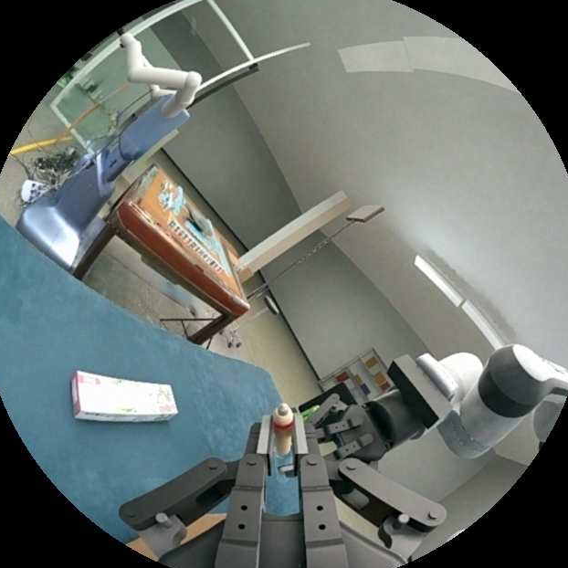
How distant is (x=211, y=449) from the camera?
33.8cm

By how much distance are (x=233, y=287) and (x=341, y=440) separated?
120.6 centimetres

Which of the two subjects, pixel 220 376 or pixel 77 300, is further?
pixel 220 376

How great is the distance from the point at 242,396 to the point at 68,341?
0.532m

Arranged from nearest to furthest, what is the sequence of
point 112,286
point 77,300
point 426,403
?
point 426,403
point 77,300
point 112,286

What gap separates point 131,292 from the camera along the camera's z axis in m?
1.356

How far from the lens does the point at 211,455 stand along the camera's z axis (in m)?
0.326

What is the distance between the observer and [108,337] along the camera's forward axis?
0.296 meters

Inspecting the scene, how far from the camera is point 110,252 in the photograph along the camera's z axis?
1.310 metres

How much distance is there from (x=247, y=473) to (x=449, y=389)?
209 mm

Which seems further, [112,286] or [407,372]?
[112,286]

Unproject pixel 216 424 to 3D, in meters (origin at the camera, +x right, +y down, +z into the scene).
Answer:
(-0.165, 0.343, 0.417)

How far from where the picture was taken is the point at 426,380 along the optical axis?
0.176m

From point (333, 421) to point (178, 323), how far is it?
60.71 inches

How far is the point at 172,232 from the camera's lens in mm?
895

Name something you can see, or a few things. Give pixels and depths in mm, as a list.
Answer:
- white long carton (112, 396): 203 mm
- beige pen-like stick (286, 418): 106 mm

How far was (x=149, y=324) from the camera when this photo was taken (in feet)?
1.434

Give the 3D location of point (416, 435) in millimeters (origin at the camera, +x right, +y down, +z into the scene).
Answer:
(171, 194, 182)
